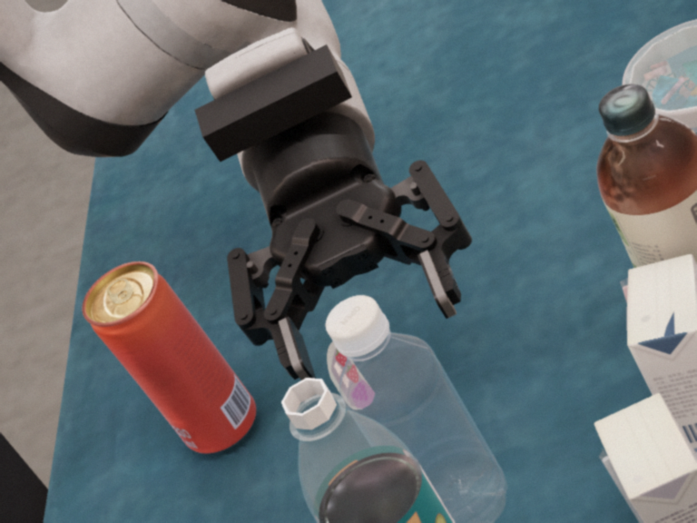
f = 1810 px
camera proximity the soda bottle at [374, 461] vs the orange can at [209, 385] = soda bottle
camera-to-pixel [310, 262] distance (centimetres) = 108
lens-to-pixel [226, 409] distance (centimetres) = 123
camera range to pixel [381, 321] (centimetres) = 102
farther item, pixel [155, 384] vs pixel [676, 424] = pixel [155, 384]
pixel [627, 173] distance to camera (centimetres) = 103
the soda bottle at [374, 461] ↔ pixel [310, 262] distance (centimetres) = 21
